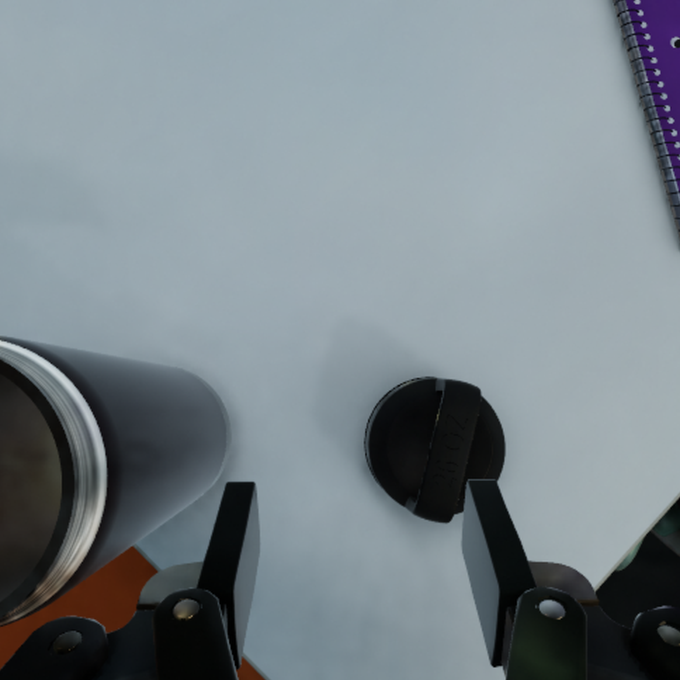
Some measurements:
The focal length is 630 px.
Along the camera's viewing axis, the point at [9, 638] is 41.9 in out.
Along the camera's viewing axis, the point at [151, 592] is 4.8 in out.
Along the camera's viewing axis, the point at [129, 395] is 8.6 in out.
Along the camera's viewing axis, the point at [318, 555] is 14.6 in out.
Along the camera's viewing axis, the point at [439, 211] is 15.4 in out.
